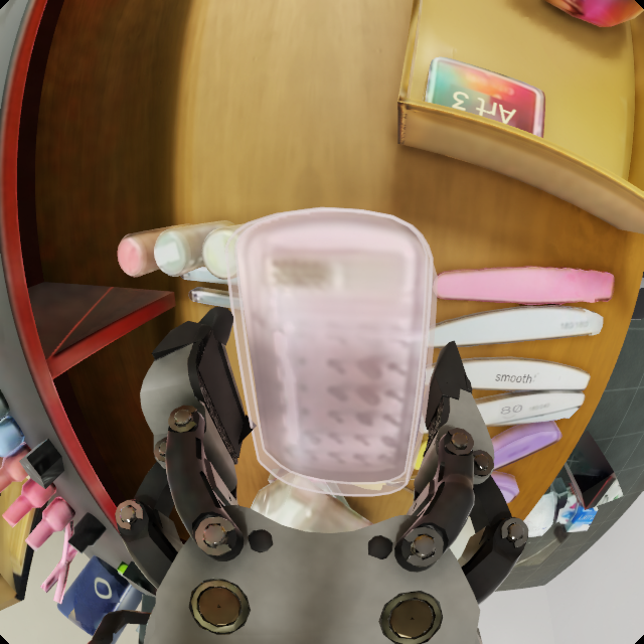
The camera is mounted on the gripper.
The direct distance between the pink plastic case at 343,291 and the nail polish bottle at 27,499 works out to 0.359 meters.
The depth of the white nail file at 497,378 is 0.244 meters.
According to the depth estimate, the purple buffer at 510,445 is 0.249 meters from the camera.
